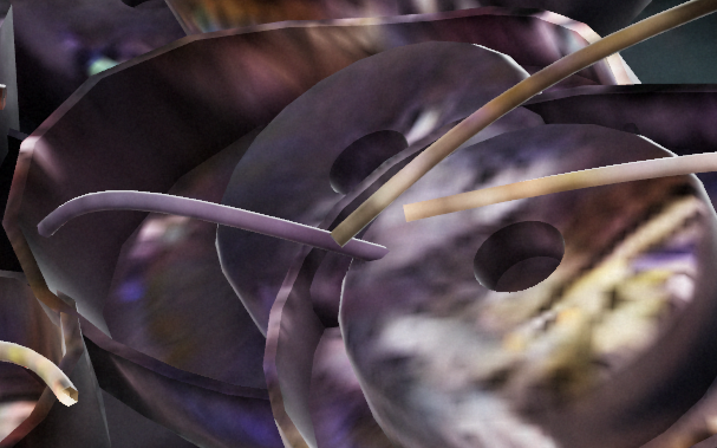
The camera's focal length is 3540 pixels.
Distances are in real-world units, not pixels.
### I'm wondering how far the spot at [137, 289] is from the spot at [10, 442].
Roughly 4.6 cm.

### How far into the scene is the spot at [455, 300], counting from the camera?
Roughly 39.9 cm.

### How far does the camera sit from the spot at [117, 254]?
Roughly 47.1 cm.

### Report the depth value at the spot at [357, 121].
Roughly 44.1 cm.

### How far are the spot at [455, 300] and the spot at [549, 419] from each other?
Roughly 2.0 cm.

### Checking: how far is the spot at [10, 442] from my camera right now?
Roughly 42.3 cm.

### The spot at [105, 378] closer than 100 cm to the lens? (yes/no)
Yes.

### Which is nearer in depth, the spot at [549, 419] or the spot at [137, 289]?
The spot at [549, 419].

